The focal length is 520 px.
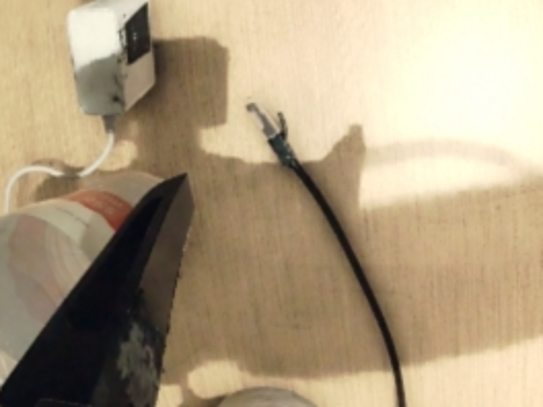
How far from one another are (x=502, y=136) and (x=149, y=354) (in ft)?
0.785

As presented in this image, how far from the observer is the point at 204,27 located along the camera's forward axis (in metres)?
0.274

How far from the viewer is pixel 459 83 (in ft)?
0.859

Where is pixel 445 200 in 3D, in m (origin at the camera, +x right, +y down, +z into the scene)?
(0.097, -0.001, 0.277)

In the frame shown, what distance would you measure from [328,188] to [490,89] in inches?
4.18

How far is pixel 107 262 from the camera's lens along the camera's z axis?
0.097m

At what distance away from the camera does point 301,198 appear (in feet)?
0.945

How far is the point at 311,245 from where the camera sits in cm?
29.3

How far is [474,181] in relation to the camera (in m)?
0.272

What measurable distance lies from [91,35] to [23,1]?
0.103 m

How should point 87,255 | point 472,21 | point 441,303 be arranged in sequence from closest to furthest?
point 87,255 → point 472,21 → point 441,303

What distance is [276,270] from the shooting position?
0.299 metres

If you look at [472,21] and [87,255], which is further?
[472,21]

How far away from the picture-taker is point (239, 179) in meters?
0.290

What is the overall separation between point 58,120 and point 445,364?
28.3 centimetres

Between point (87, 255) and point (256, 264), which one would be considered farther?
point (256, 264)

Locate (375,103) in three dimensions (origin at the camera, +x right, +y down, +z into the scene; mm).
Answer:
(56, -54, 271)
